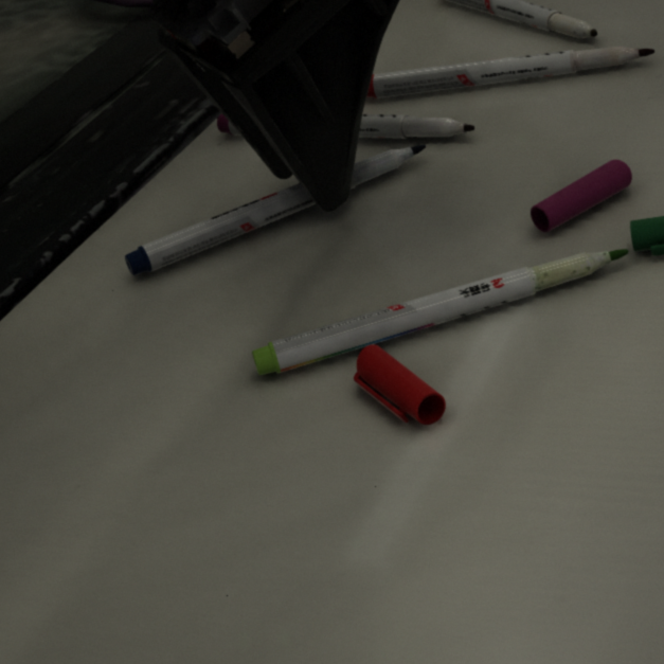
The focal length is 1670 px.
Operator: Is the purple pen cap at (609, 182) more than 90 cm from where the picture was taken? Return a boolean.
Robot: false
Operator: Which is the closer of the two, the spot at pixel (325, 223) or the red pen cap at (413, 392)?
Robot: the red pen cap at (413, 392)
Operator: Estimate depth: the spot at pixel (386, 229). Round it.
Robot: 65 cm
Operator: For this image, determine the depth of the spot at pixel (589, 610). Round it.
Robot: 43 cm
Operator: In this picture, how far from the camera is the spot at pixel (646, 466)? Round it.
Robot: 48 cm
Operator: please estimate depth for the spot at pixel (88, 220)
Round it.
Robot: 72 cm
